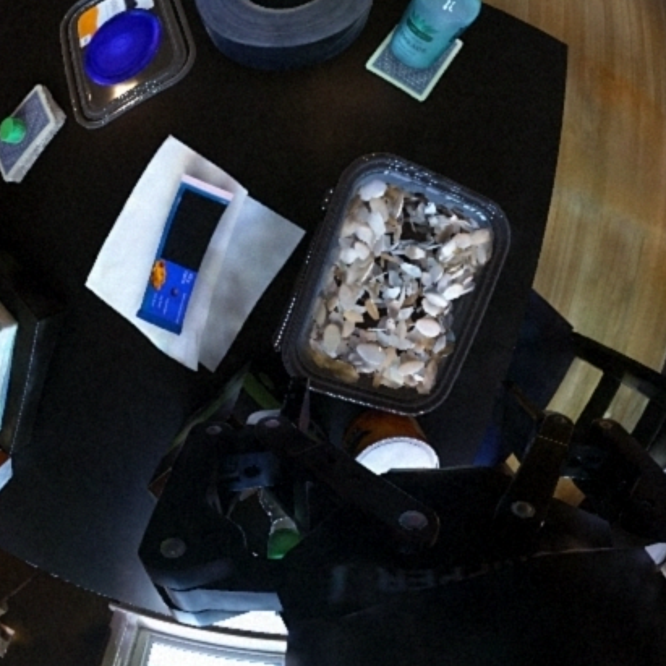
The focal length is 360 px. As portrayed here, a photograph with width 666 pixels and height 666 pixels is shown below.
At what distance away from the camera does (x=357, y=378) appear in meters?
0.294

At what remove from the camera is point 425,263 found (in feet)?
0.908

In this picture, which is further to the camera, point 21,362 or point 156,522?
point 21,362

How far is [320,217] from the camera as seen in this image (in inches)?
11.91

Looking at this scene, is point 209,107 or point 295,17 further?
point 209,107

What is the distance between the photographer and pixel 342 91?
10.62 inches

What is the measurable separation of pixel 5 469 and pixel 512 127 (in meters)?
0.767

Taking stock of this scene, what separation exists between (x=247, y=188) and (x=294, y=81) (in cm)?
10.7

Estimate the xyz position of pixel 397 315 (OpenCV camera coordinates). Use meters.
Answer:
(0.052, -0.014, 0.284)

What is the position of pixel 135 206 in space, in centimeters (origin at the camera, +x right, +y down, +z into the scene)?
(-18.4, -11.3, 28.4)

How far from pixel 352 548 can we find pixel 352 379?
0.742 feet

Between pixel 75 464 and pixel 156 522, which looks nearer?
pixel 156 522

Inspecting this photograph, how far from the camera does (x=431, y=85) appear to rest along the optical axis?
26.8 cm

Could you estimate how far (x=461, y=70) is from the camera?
0.872ft

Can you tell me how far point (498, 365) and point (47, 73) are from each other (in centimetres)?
59.5

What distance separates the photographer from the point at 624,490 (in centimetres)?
8.4

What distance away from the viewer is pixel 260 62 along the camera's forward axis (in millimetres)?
242
